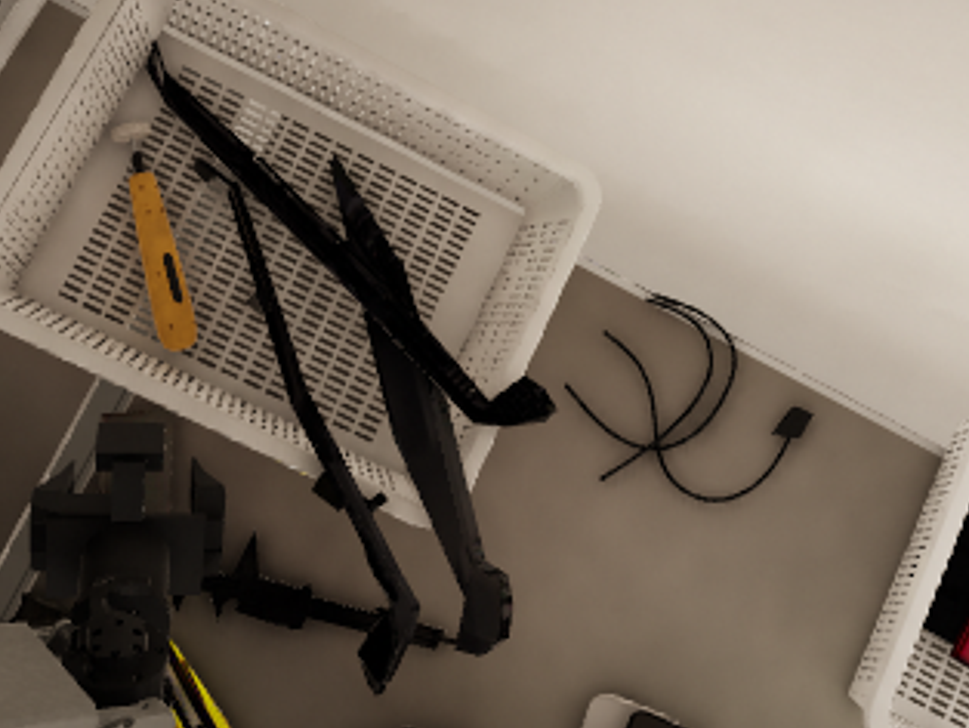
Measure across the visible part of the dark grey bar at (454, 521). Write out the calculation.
Physical span ≈ 22.1 cm
Opposite edges: (405, 352), (492, 650)
Apparent span = √((492 - 405)² + (650 - 352)²) = 310 px
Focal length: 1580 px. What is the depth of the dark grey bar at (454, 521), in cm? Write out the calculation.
Depth = focal length × physical span / apparent span = 1580 × 22.1 / 310 = 112.6 cm
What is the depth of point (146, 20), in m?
1.174
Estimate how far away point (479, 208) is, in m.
1.261
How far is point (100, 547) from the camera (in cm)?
103.4
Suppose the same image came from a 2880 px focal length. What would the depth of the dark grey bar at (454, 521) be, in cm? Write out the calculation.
Depth = focal length × physical span / apparent span = 2880 × 22.1 / 310 = 205.3 cm
